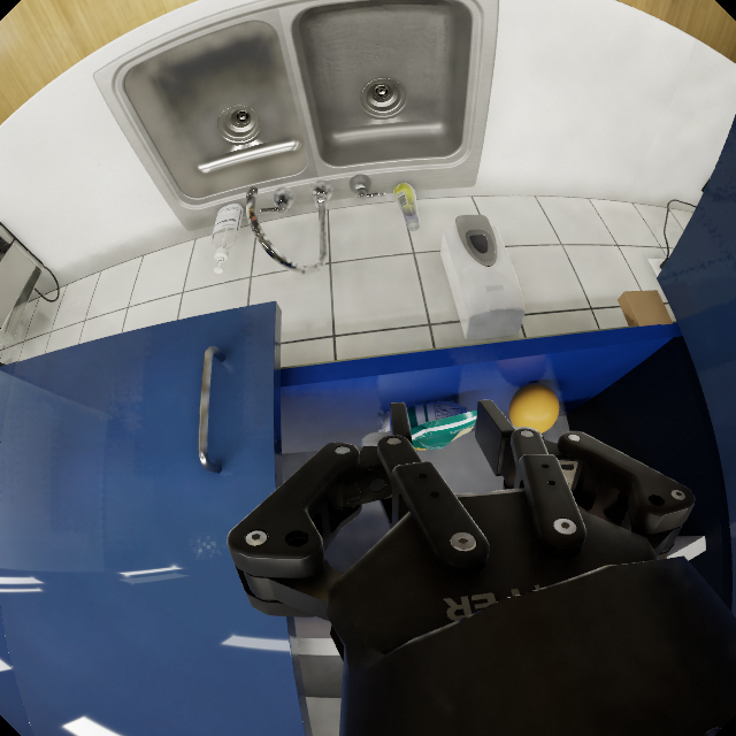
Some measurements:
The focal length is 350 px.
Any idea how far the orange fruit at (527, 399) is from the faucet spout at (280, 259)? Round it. 18 inches
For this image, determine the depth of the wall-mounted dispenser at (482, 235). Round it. 26 inches
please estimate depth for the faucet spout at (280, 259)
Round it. 23 inches
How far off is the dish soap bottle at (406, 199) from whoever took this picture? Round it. 31 inches
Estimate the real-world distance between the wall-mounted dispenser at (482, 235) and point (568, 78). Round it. 18 inches
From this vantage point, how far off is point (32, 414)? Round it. 12 inches
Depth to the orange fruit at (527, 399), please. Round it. 14 inches
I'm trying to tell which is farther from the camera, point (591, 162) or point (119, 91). point (591, 162)
